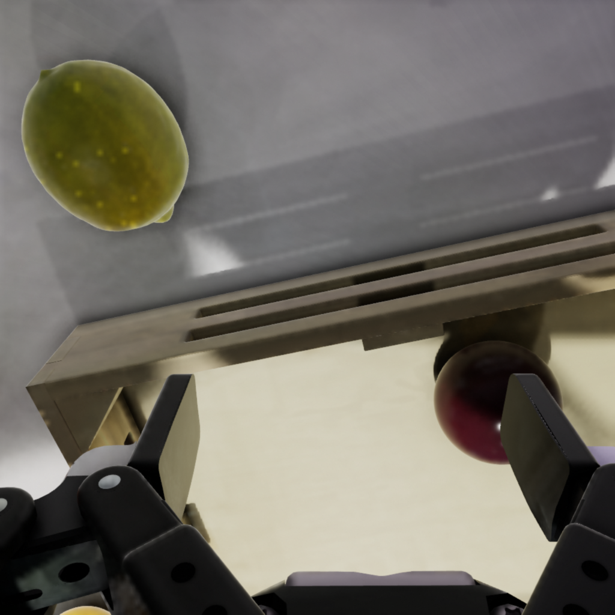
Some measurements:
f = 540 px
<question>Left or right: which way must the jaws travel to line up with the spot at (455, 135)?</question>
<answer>right</answer>
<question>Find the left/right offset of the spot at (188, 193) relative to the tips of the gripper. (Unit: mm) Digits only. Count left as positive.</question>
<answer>63</answer>
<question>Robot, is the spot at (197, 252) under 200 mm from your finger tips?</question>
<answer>yes</answer>
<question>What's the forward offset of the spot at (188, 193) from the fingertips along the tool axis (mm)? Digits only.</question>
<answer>96</answer>
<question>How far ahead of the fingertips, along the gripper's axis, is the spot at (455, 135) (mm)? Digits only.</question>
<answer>94</answer>
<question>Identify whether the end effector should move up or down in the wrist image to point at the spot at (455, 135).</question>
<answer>up</answer>
